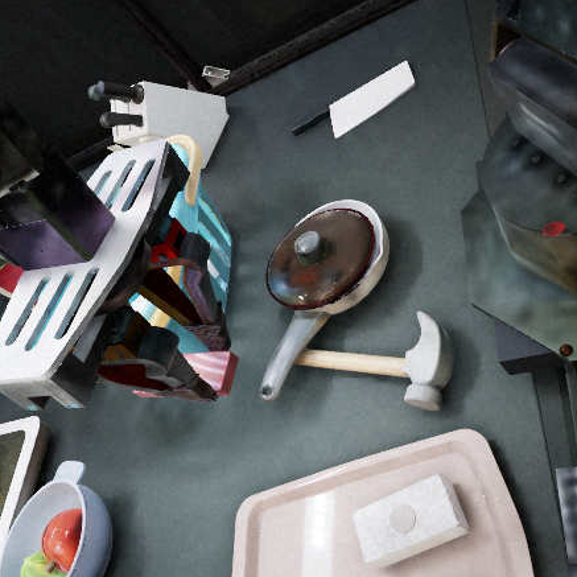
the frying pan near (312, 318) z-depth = 21 in
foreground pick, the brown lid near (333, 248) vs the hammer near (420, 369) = The hammer
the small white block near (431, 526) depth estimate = 16 in
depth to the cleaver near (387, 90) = 27 in
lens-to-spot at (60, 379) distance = 10 in
